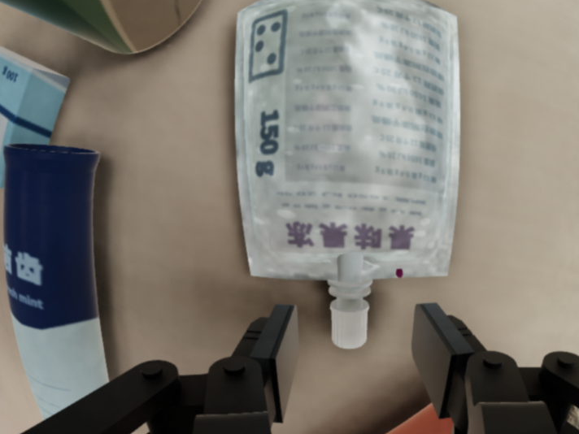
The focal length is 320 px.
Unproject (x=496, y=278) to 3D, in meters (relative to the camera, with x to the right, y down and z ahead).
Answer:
(0.088, 0.027, 0.116)

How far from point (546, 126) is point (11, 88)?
25.0cm

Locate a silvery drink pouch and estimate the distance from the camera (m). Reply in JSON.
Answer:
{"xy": [372, 67], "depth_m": 0.088}

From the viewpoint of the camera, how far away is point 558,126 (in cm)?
10.1

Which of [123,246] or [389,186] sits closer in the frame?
[389,186]

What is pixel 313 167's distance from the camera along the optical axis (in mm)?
98

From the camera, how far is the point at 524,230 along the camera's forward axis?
0.363 feet

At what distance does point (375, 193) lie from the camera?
0.319 feet

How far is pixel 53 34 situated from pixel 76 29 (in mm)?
88

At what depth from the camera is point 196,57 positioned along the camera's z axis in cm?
12.2

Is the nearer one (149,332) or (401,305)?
(401,305)

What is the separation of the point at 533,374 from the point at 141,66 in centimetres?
18.1

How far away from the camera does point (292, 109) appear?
9.6 centimetres

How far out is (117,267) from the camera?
0.469ft

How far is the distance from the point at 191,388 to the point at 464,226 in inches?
4.41

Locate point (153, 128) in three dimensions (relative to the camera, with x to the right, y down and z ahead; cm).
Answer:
(-6.1, -3.8, 13.0)

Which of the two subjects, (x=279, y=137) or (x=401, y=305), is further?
(x=401, y=305)

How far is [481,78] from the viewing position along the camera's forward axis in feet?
0.34
